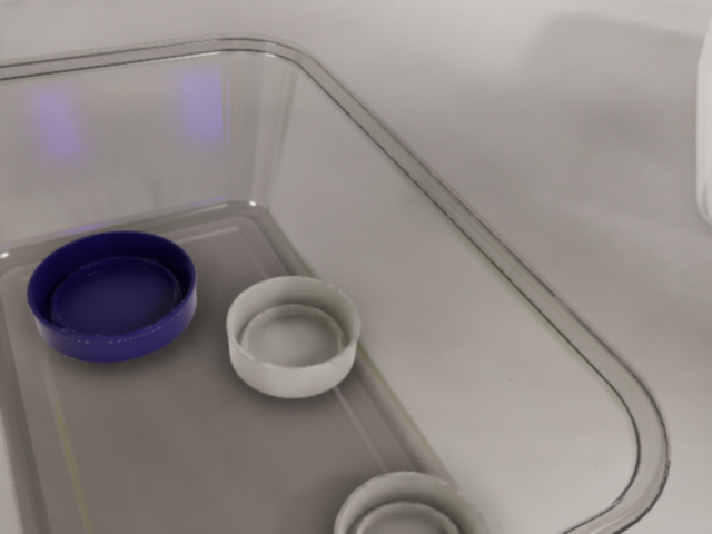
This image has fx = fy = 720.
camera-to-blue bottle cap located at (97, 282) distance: 20 centimeters
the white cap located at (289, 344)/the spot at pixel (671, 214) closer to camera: the white cap located at (289, 344)
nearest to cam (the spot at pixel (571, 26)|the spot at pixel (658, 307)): the spot at pixel (658, 307)
